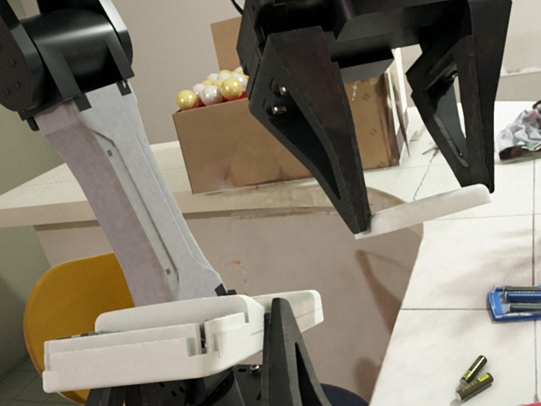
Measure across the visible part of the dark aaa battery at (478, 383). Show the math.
Physical span ≈ 4.4 cm
Edges: (456, 397), (492, 375)
Span in pixels = sqrt((492 - 456)^2 + (397 - 375)^2) = 42 px
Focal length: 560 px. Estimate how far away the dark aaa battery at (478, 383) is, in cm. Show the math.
Distance from the camera = focal length * physical span / span in pixels = 560 * 4.4 / 42 = 58.7 cm
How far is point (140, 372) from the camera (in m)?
0.146
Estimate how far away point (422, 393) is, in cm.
58.2
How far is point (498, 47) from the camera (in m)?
0.229
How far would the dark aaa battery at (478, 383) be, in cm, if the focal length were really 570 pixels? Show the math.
Distance from the camera = focal length * physical span / span in pixels = 570 * 4.4 / 42 = 59.7 cm
